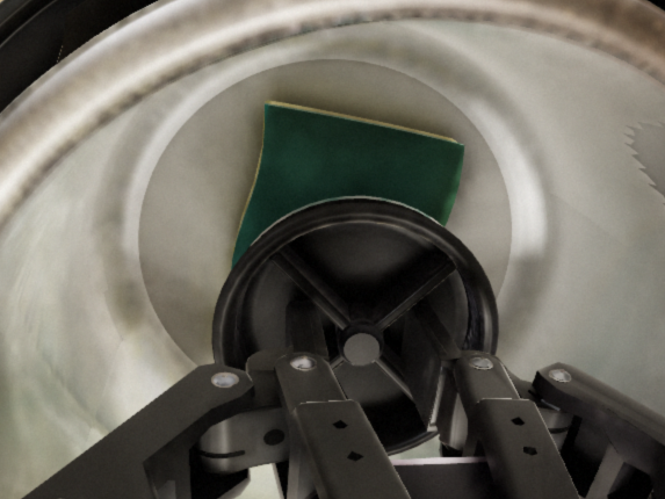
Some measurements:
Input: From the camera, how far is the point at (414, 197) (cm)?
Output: approx. 20.6 cm
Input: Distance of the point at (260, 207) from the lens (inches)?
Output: approx. 7.8 in
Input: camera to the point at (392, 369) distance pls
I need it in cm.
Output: approx. 17.0 cm
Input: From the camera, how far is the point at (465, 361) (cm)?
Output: approx. 13.0 cm
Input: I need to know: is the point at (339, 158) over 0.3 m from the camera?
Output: no
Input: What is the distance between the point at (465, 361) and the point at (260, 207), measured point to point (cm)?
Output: approx. 9.7 cm
